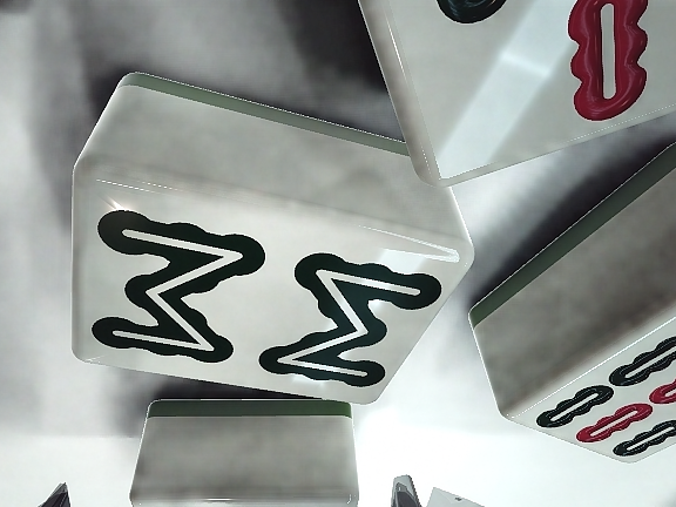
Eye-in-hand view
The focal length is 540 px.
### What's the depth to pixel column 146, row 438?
Around 4.3 inches

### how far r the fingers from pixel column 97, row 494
Around 2.5 inches

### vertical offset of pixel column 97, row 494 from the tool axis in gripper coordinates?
Down: 1.1 inches

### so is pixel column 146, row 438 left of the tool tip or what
Yes

